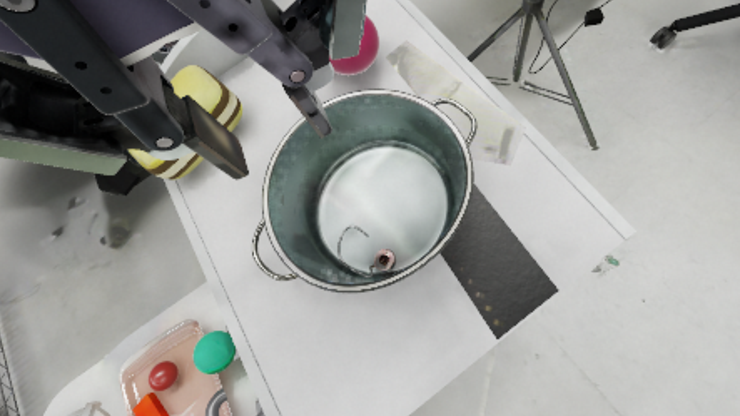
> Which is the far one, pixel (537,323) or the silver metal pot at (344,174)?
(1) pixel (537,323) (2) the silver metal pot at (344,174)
(1)
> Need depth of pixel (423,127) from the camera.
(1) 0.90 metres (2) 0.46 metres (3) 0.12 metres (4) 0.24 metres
(4)
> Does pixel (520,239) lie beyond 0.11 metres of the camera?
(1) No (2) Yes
(2)
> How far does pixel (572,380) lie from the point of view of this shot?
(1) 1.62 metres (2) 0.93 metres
(2)
